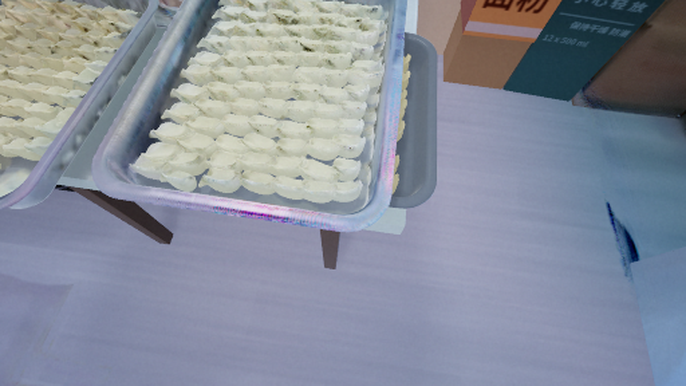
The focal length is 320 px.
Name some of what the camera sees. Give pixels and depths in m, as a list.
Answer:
- rectangular tray (42, 174): 0.360 m
- dumpling rows (202, 126): 0.364 m
- raw dumpling (354, 144): 0.363 m

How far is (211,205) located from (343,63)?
251 millimetres

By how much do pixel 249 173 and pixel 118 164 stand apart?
0.433 feet

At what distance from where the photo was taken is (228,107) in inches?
15.14

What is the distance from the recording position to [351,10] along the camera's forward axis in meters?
0.469

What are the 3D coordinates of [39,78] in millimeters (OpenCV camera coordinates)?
(-419, -158, 447)

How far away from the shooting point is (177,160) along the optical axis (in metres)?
0.344

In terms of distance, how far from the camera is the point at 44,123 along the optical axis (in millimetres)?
410

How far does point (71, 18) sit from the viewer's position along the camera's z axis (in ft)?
1.636

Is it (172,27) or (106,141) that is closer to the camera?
(106,141)

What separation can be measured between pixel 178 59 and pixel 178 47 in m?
0.015

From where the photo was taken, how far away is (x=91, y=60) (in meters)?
0.477

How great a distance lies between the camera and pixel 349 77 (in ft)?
1.378

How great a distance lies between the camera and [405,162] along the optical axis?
0.438 meters

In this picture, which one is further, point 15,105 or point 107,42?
point 107,42

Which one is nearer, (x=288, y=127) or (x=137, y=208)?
(x=288, y=127)

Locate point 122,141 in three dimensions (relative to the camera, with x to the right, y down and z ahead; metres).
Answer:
(-0.230, -0.054, 0.338)

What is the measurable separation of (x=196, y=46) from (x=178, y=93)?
10.1cm
